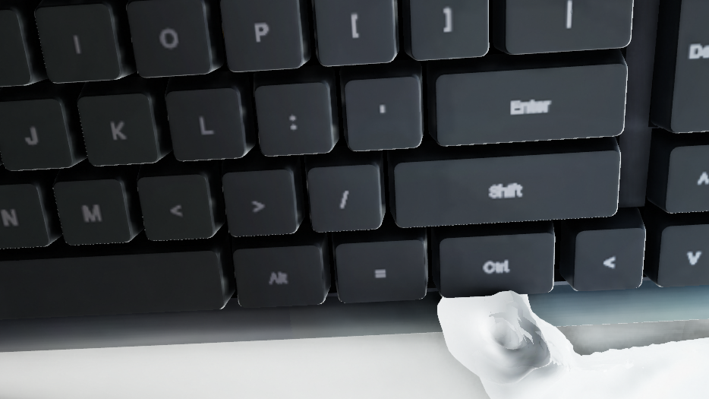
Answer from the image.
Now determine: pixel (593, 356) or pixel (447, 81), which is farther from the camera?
pixel (593, 356)
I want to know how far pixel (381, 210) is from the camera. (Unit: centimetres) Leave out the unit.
19.0
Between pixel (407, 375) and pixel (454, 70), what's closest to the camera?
pixel (454, 70)
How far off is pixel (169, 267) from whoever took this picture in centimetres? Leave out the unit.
19.6
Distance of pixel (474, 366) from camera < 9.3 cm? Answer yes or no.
No.
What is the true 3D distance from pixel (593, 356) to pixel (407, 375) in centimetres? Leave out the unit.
5.0
